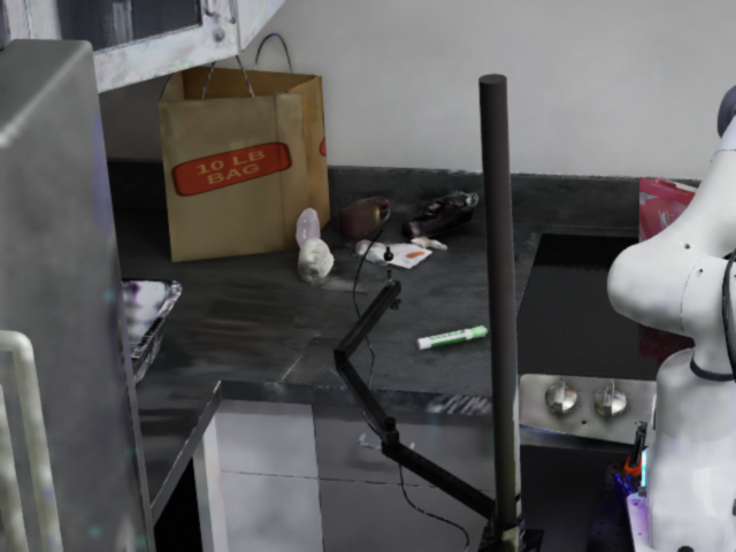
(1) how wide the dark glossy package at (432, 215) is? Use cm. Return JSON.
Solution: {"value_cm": 6}
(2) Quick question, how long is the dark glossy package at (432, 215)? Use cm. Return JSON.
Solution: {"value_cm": 15}
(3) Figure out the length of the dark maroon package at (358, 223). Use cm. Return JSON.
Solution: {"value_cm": 11}
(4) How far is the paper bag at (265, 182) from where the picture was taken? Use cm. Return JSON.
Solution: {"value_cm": 361}
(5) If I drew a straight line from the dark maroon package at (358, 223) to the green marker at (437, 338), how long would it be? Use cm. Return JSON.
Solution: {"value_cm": 45}
